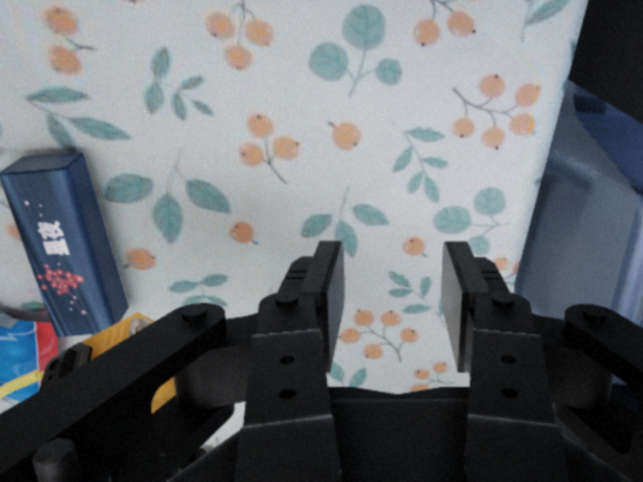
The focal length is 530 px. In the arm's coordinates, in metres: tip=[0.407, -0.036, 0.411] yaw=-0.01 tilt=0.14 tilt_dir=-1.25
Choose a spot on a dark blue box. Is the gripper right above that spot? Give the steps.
Dark blue box: pixel (77, 242)
Going straight down, the gripper lands at: (372, 70)
Error right in the picture ≈ -0.248 m
Error up in the picture ≈ -0.132 m
Picture right, in the arm's axes = (cos(yaw), sin(yaw)) = (cos(-0.01), sin(-0.01)) = (1.000, -0.010)
Picture up, in the arm's axes = (-sin(yaw), cos(yaw)) = (0.010, 1.000)
Move = error right · picture right + error up · picture up = -0.248 · (1.000, -0.010) + (-0.132) · (0.010, 1.000) = (-0.249, -0.130) m
New position = tip + move = (0.407, -0.036) + (-0.249, -0.130) = (0.158, -0.166) m
Length of the move = √((-0.249)² + (-0.130)²) = 0.281 m
Lined up (within 0.02 m)? 0.281 ≥ 0.02, so no
